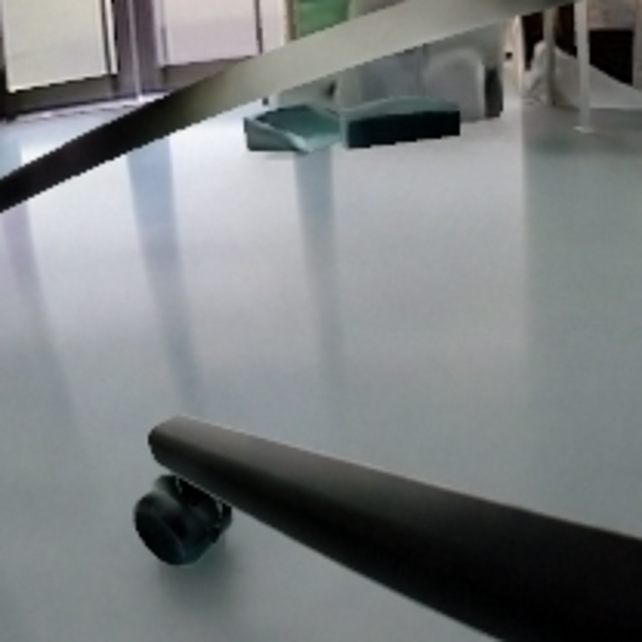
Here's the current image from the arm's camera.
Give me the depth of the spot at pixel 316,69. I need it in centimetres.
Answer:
13.6 cm
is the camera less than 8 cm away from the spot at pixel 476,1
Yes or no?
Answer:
no
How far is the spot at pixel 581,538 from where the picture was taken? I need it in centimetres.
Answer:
20.5 cm
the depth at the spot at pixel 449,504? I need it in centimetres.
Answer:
24.2 cm
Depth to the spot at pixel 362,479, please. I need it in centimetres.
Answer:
27.4 cm
